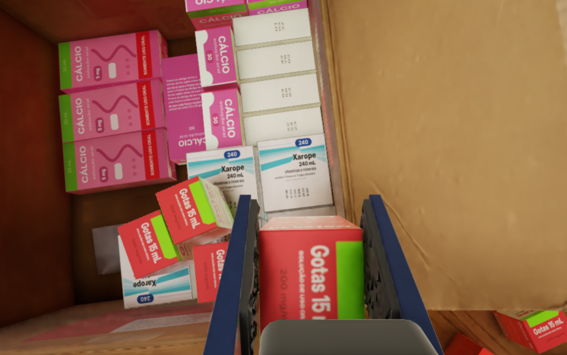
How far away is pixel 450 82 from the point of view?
10.10 inches

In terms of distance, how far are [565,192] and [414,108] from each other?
0.085m

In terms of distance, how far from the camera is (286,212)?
0.437 m

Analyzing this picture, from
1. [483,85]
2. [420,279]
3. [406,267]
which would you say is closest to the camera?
[406,267]

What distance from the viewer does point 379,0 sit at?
290mm

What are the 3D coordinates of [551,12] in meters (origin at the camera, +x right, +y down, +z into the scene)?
(0.121, -0.074, 0.224)

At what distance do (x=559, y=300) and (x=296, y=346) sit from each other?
202mm

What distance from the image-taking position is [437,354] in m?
0.063

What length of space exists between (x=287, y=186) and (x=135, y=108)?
233mm

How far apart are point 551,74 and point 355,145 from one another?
11.3 centimetres

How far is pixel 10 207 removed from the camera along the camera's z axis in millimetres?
465

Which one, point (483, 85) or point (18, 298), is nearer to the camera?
point (483, 85)

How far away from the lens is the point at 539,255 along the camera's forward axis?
0.751ft

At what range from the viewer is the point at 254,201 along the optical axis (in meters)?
0.161

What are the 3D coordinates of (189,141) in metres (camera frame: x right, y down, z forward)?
(-0.106, -0.040, 0.558)

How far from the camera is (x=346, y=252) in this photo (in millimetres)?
155

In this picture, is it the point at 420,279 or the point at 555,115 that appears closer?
the point at 555,115
